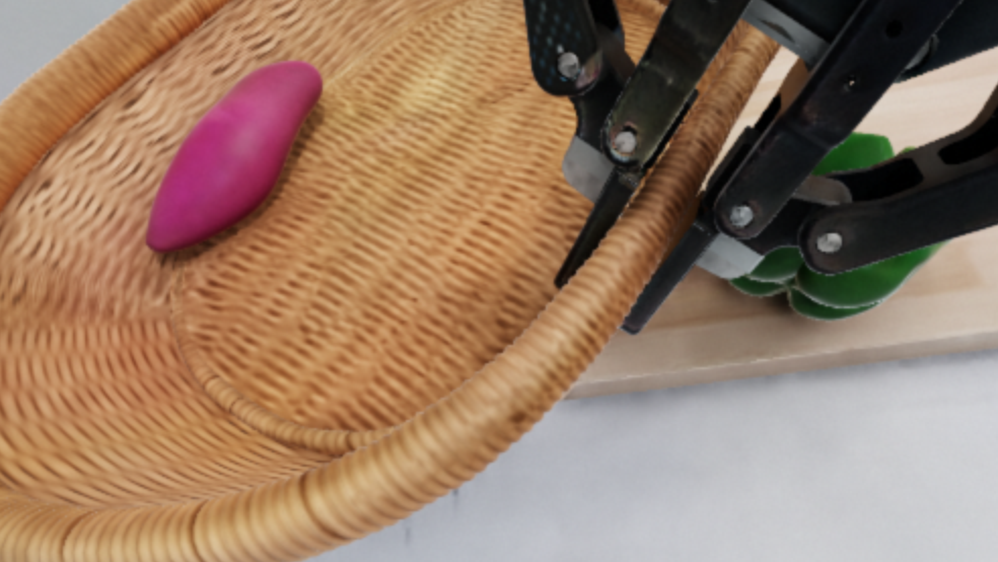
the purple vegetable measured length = 0.099 m.
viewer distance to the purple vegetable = 0.228 m.
